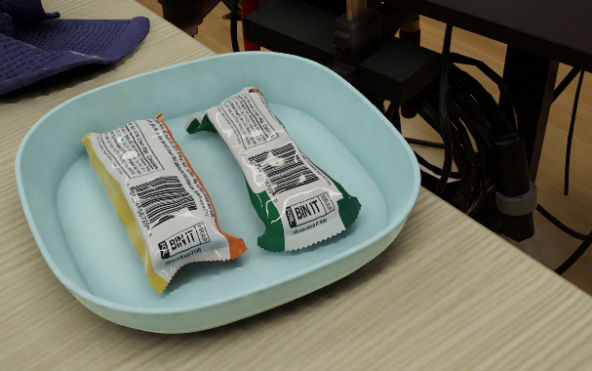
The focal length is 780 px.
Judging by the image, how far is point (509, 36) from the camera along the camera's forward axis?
0.499 metres

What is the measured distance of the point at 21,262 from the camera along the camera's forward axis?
38.2 centimetres

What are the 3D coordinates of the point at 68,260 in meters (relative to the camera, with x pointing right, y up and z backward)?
(-0.106, -0.035, -0.365)

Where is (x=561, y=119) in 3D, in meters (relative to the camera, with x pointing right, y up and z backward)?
(0.565, 0.140, -1.676)

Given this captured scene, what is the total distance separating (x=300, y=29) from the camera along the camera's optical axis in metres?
0.607

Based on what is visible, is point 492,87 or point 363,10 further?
point 492,87

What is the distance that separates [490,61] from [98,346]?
1662 millimetres

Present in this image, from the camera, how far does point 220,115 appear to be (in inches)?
16.43

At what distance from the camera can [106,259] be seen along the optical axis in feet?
1.231

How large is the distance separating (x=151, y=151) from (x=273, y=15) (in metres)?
0.267

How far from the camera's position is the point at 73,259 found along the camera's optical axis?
375 mm

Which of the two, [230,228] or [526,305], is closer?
[526,305]

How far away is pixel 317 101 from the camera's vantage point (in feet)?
1.490

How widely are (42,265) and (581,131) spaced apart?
1.460 metres

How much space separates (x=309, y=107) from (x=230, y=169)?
6.7 centimetres

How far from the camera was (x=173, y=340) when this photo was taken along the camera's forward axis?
34.1cm

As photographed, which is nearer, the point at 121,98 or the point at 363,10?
the point at 121,98
